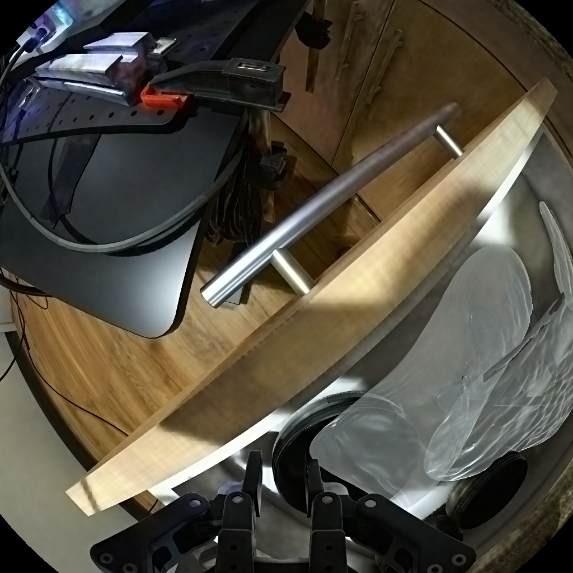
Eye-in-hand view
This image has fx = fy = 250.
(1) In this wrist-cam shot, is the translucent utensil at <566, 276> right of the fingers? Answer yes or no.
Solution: yes
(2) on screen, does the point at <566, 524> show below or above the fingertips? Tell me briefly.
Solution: The point at <566, 524> appears below the fingertips in the image.
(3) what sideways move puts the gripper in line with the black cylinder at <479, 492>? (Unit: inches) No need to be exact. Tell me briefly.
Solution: Maybe 8in to the right.
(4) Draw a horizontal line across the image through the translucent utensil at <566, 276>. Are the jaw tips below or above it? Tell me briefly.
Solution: In the image, the jaw tips are below the translucent utensil at <566, 276>.
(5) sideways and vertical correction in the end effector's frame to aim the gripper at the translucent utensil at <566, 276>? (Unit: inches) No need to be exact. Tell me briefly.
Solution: It's 11in to the right and 5in up.
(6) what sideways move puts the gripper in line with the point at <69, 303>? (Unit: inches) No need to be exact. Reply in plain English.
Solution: 6in to the left to line up with the point at <69, 303>.
